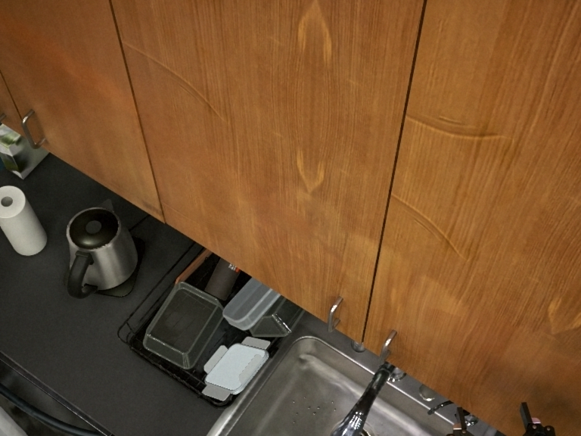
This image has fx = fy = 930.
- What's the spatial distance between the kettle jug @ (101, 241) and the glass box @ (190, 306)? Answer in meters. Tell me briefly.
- The 3D distance between the kettle jug @ (101, 241) and the glass box @ (190, 306) comes to 0.25 metres.
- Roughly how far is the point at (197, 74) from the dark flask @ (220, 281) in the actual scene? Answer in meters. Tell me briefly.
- Between the point at (197, 74) and the dark flask @ (220, 281), the distance is 0.97 metres.
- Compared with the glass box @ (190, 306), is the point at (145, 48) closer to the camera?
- yes
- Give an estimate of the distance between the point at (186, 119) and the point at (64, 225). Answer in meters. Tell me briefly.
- The point at (64, 225) lies at a distance from the point at (186, 119) of about 1.09 metres.
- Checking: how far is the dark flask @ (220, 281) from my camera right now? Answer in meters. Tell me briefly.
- From the viewpoint of this photo, the dark flask @ (220, 281) is 2.19 metres away.
